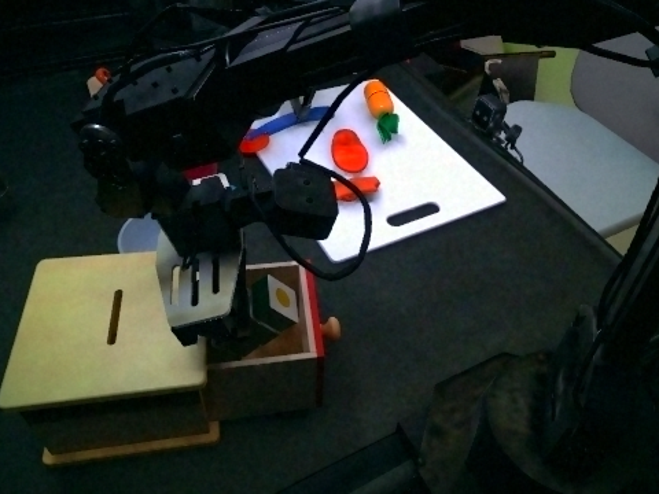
Which would the camera see as farther away: point (146, 7) or the orange toy carrot at (382, 104)?
point (146, 7)
What distance separates point (191, 312) from the orange toy carrot at (382, 104) in mm?
570 millimeters
Kindly provide the distance between point (89, 264) and point (441, 13). (Unit: mm)
418 millimeters
At what distance from the camera does point (180, 209) appear in mm?
395 millimeters
Estimate depth: point (191, 312). (Unit: mm)
394 millimeters
